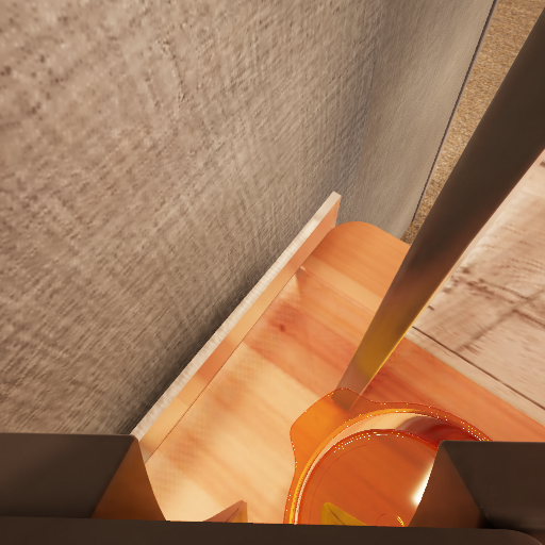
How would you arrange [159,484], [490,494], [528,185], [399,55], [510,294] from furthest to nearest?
1. [399,55]
2. [159,484]
3. [510,294]
4. [528,185]
5. [490,494]

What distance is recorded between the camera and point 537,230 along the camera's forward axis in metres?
0.107

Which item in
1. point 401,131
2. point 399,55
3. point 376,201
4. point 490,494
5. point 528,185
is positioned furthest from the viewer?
point 376,201

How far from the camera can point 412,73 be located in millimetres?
348

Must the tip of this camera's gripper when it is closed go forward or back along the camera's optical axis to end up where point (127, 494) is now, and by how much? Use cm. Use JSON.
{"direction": "back", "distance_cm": 9.8}

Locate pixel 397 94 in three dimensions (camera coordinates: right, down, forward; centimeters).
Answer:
(10.2, -14.6, 34.1)

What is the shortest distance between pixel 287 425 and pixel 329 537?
0.155m

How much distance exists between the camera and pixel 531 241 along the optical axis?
0.362ft

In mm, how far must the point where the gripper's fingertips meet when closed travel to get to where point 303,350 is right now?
72

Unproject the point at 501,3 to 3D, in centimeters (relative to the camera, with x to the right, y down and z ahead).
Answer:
(64.8, -76.0, 118.0)

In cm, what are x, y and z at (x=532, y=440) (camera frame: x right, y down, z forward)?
(11.1, 7.2, 17.8)

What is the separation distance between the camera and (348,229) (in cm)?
22.8

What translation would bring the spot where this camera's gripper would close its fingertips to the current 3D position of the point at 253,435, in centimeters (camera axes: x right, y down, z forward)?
(-1.2, -1.1, 3.8)

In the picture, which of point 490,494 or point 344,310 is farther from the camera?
point 344,310

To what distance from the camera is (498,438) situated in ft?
0.587

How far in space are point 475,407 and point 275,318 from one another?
0.321 feet

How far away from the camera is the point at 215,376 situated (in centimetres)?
19.3

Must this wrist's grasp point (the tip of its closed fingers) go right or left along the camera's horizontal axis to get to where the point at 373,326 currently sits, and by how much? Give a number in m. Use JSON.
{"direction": "right", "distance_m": 0.024}

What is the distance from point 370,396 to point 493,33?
1.288m

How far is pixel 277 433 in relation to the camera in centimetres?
18.1

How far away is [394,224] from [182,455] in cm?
56.8

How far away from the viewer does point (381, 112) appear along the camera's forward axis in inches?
12.94

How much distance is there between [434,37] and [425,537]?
40.6 centimetres

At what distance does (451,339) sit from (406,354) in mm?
27

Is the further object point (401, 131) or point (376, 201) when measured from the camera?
point (376, 201)

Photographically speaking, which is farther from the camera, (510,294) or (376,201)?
(376,201)

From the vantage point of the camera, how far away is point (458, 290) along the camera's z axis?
5.75 inches
